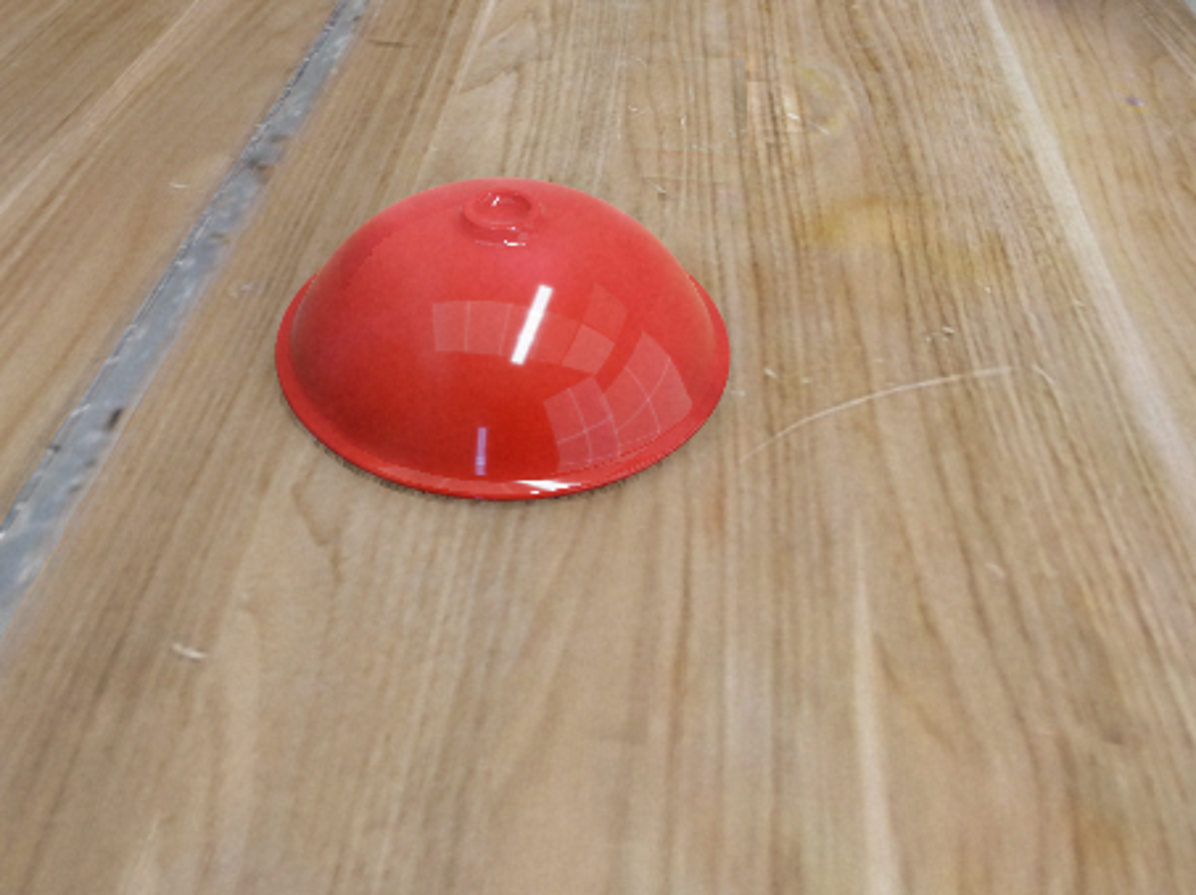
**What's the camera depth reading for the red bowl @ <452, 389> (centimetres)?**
Roughly 36.6 centimeters from the viewpoint.

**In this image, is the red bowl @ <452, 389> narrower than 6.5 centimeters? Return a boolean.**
false

